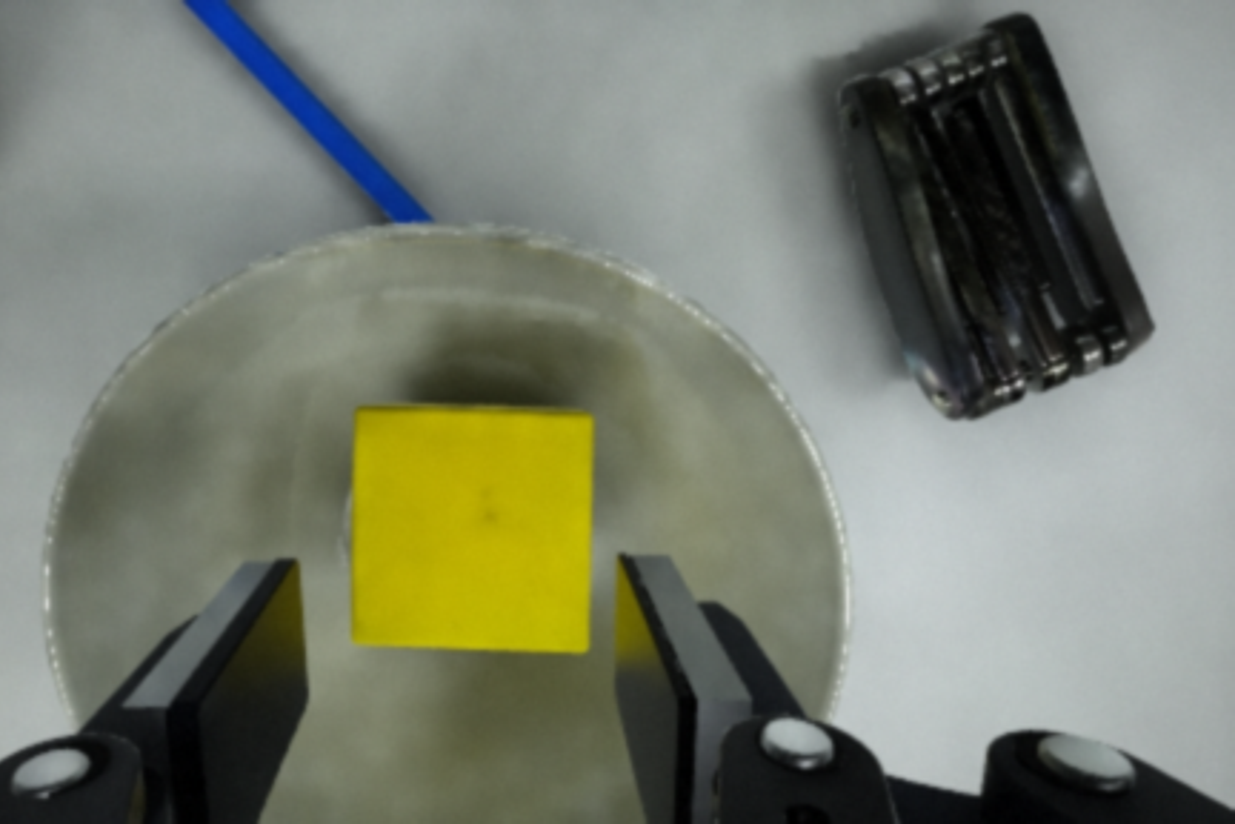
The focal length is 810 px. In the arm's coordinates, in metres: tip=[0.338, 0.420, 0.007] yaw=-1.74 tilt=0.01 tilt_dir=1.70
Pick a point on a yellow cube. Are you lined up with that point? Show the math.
Yellow cube: at (464, 476)
Going straight down, the gripper lands at: (484, 500)
Gap right in the picture ≈ -0.004 m
Gap up in the picture ≈ 0.004 m
Picture right, in the arm's axes = (cos(yaw), sin(yaw)) = (cos(-1.74), sin(-1.74)) = (-0.168, -0.986)
Picture up, in the arm's axes = (-sin(yaw), cos(yaw)) = (0.986, -0.168)
Move = gap right * picture right + gap up * picture up = -0.004 * (-0.168, -0.986) + 0.004 * (0.986, -0.168) = (0.005, 0.003) m
New position = tip + move = (0.338, 0.420) + (0.005, 0.003) = (0.343, 0.423) m
Length of the move = sqrt(0.005^2 + 0.003^2) = 0.006 m
Lined up (within 0.02 m)? 0.006 < 0.02, so yes
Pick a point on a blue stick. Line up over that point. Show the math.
Blue stick: at (221, 24)
Going straight down, the gripper lands at: (484, 500)
Gap right in the picture ≈ -0.068 m
Gap up in the picture ≈ 0.105 m
Picture right, in the arm's axes = (cos(yaw), sin(yaw)) = (cos(-1.74), sin(-1.74)) = (-0.168, -0.986)
Picture up, in the arm's axes = (-sin(yaw), cos(yaw)) = (0.986, -0.168)
Move = gap right * picture right + gap up * picture up = -0.068 * (-0.168, -0.986) + 0.105 * (0.986, -0.168) = (0.115, 0.049) m
New position = tip + move = (0.338, 0.420) + (0.115, 0.049) = (0.453, 0.469) m
Length of the move = sqrt(0.115^2 + 0.049^2) = 0.125 m
Lined up before moving (within 0.02 m)? 0.125 >= 0.02, so no
